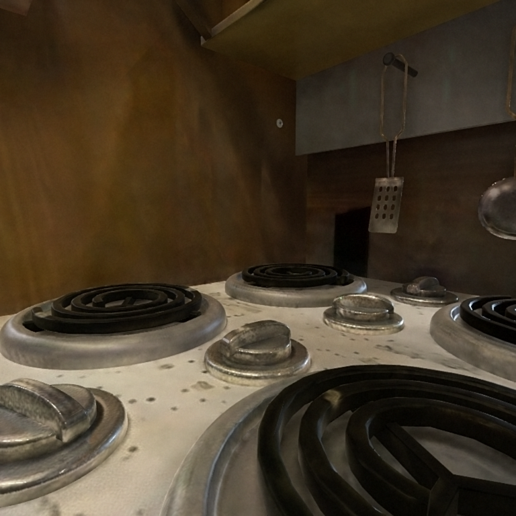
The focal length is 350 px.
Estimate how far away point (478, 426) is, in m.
0.096
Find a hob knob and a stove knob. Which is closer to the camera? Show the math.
Hob knob: at (260, 346), depth ≈ 16.4 cm
Stove knob: at (70, 412), depth ≈ 10.3 cm
Compare the depths: 10.3 < 16.4
Answer: stove knob
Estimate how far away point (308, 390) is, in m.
0.114
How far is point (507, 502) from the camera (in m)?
0.076
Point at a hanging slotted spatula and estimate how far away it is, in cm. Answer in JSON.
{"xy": [377, 224], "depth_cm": 31.0}
